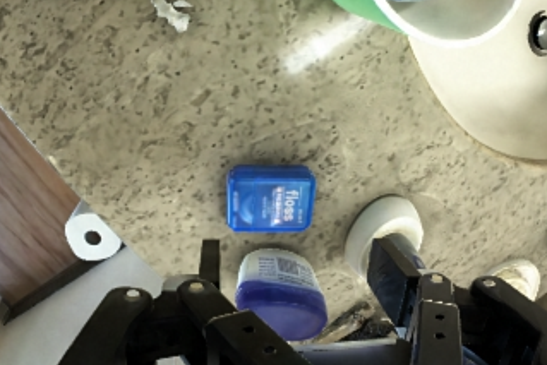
Input: What's the actual width across the blue floss box at (261, 191)? Answer in m. No need to be exact. Return JSON.
Output: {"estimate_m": 0.05}
